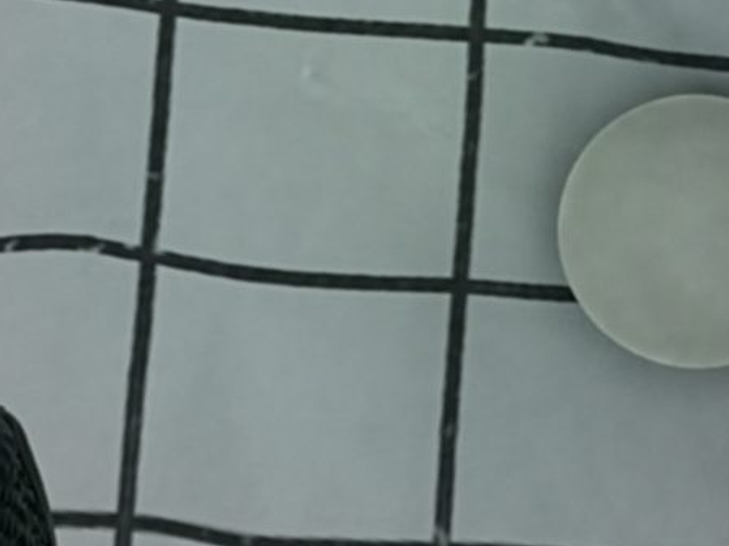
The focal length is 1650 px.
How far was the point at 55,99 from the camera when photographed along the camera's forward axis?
0.248m

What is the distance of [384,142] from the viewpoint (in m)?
0.253

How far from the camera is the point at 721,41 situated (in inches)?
10.19

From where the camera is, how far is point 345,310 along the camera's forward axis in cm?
25.3

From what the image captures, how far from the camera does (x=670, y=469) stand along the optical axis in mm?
258

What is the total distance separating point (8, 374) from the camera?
0.247 m

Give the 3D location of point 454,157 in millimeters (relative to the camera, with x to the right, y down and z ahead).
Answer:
(14, -18, 254)

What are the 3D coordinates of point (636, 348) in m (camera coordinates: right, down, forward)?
(0.038, 0.011, 0.234)

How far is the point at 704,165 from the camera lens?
0.221m

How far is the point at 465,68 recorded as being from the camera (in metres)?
0.254

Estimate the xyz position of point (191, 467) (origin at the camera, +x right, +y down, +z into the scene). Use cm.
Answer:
(-2.6, 2.9, 25.0)

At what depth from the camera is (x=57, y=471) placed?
9.77 inches
